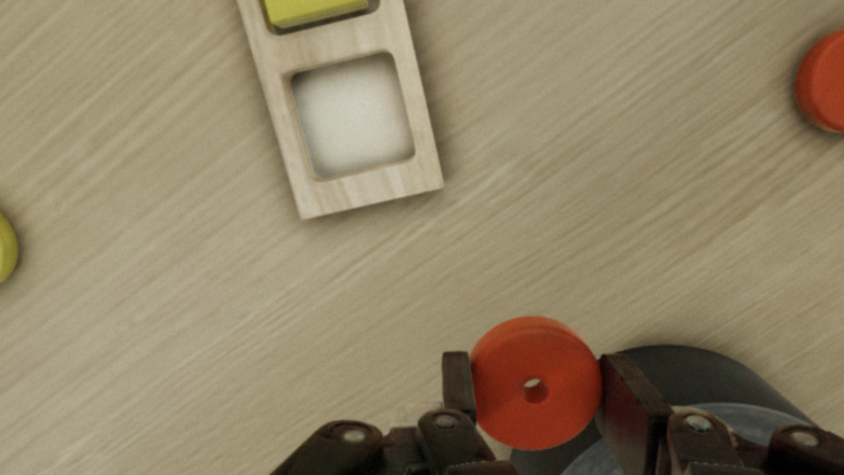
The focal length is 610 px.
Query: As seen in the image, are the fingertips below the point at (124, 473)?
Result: No.
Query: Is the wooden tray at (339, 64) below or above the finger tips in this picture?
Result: In the picture, the wooden tray at (339, 64) is above the finger tips.
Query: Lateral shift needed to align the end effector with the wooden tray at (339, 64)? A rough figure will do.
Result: Looks like 0.06 m left.
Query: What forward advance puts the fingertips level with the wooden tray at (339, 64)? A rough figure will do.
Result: 0.07 m more.
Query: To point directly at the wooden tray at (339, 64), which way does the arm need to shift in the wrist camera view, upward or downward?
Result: Move up in the image.
